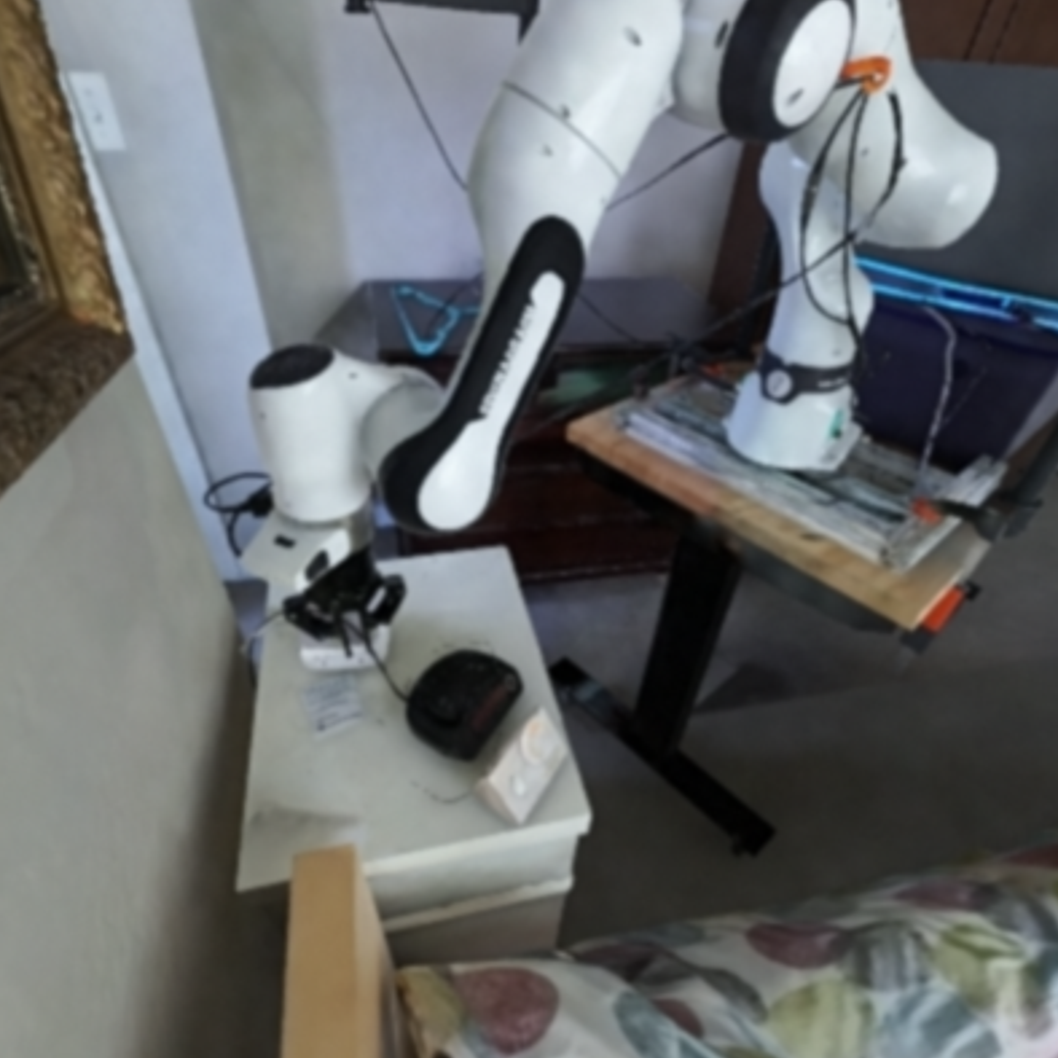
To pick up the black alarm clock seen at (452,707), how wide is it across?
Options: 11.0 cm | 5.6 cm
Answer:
11.0 cm
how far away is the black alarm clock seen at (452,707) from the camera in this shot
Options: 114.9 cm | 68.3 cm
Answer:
68.3 cm
